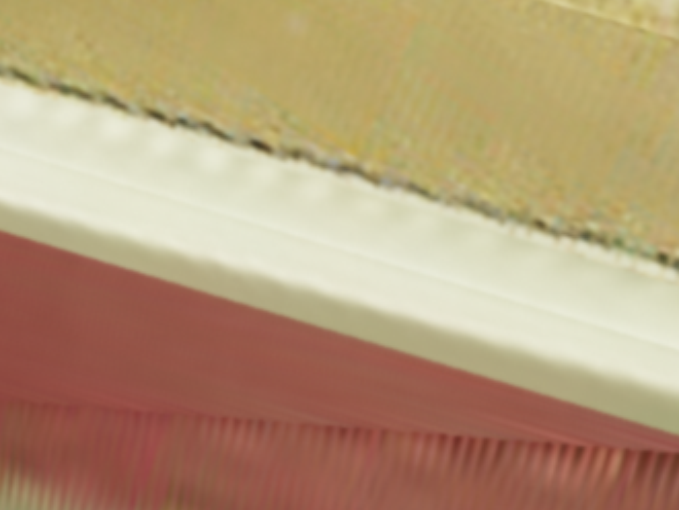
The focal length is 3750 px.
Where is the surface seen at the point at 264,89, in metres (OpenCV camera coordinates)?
(-0.019, -0.042, 0.963)

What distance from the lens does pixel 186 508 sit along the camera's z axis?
1.101 m

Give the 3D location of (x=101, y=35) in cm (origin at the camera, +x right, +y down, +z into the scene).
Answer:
(-6.1, -5.7, 96.7)

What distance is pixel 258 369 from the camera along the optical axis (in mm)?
1055

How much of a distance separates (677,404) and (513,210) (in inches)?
2.54

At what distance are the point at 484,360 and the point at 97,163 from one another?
0.112 metres

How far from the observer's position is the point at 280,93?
96.2 cm

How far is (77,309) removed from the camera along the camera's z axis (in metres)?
1.060

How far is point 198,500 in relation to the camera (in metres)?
1.097

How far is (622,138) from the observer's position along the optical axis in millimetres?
938

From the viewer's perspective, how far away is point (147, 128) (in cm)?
98.4

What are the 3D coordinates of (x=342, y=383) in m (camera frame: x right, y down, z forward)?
(0.001, 0.036, 1.049)

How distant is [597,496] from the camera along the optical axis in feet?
3.443

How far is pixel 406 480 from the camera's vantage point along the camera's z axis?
1.067m
